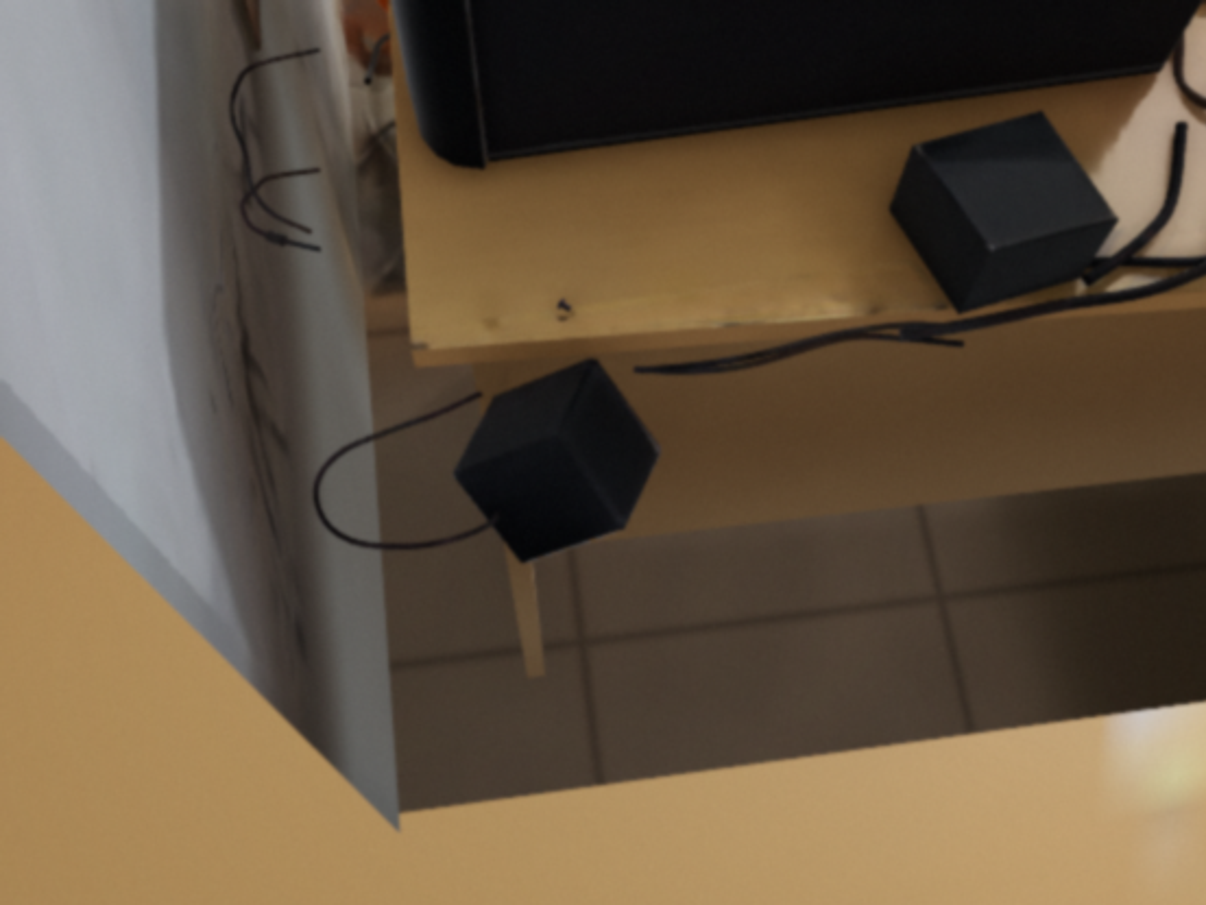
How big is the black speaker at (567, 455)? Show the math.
Physical span ≈ 9.5 cm
Edges: (484, 516), (632, 409)
Span in the image = sqrt((632 - 484)^2 + (516 - 409)^2) = 183 px
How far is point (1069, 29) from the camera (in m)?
0.670
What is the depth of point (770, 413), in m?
0.844
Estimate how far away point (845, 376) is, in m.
0.808
